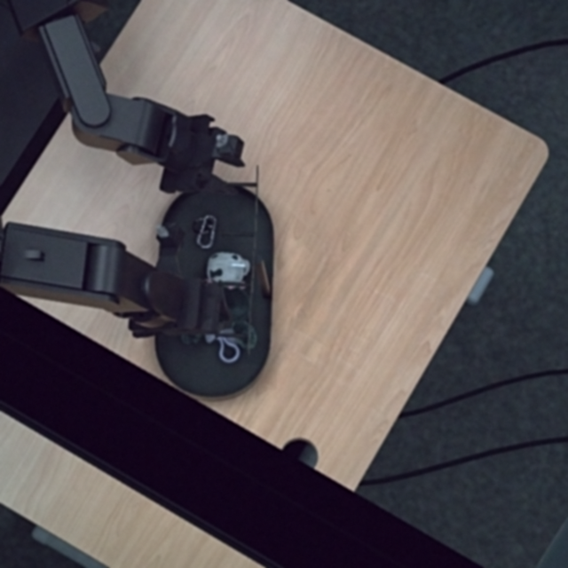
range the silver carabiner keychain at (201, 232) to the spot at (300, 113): 0.22 m
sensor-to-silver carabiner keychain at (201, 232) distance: 2.78 m
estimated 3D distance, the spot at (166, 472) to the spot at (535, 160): 1.90 m
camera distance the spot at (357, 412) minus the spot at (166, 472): 1.75 m
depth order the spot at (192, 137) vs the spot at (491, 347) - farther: The spot at (491, 347)
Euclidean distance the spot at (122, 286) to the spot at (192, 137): 0.27 m
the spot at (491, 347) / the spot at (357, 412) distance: 0.72 m
